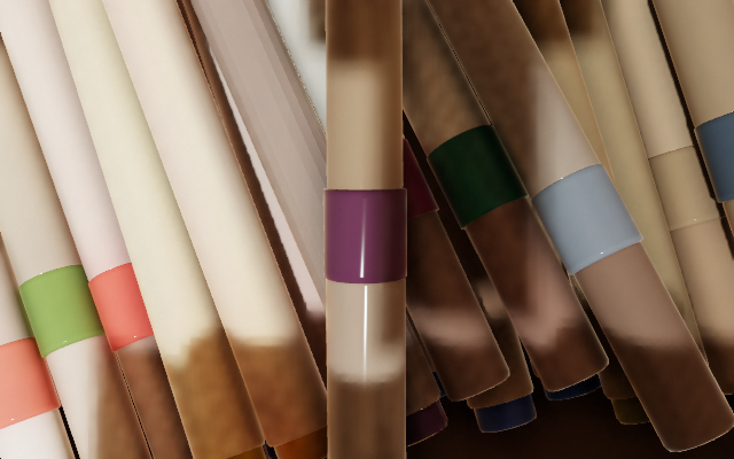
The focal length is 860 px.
- Based on this photo, what's the distance between the marker at <369, 278> and point <283, 366>? Reply in plain English.
- Around 0.8 in.
- Checking: how far is the marker at <369, 278> from my camera right now? Reply in plain English.
- I'd say 4.2 in.
- What distance separates point <682, 94> from point <416, 132>? Reply in plain English.
- They're about 1.7 in apart.
- Give me the range from the camera to point <268, 118>. Reply in plain English.
- Roughly 4.9 in.
- For this image, determine the depth of point <268, 74>. Reply in plain English.
- It's about 4.9 in away.
- Camera-to-point <682, 94> range? Reply in plain English.
- The camera is 5.2 in from point <682, 94>.
- what depth is point <244, 68> at
Reply in plain English.
- The depth is 4.9 in.
